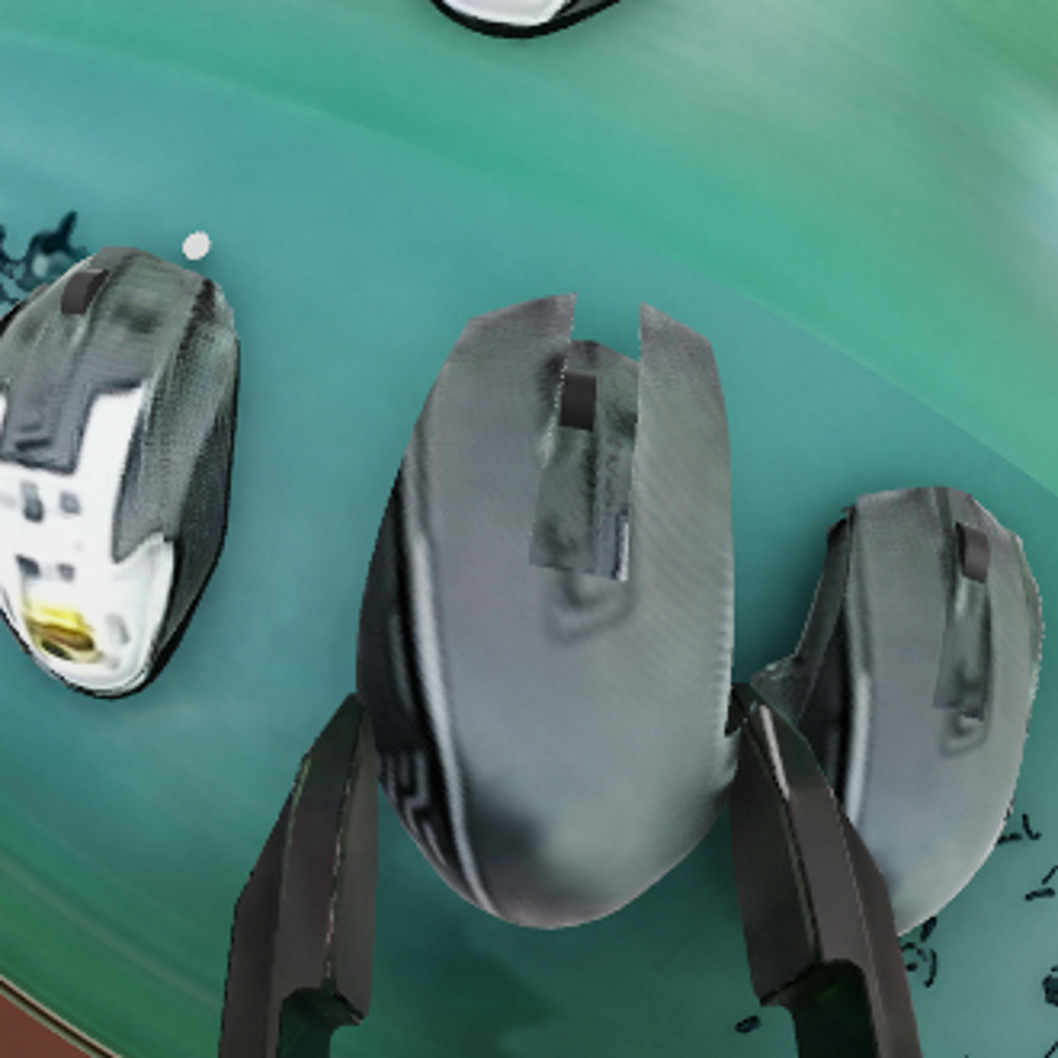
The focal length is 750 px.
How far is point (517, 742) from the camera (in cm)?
10.5
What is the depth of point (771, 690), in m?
0.166
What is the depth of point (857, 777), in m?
0.133
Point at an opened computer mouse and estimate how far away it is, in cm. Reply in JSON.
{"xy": [123, 485], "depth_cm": 15.3}
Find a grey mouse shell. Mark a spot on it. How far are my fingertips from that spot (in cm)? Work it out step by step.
Where the fingertips would meet: at (554, 699), depth ≈ 12.5 cm
Grey mouse shell: at (546, 764), depth ≈ 10.4 cm
Forward = object depth - fingertip depth = 10.4 - 12.5 = -2.1 cm
Right of the fingertips ≈ -0.3 cm
Down from the fingertips ≈ 0.5 cm
Straight-line distance = √(forward² + right² + down²) = √((-2.1)² + (-0.3)² + 0.5²) = 2.2 cm
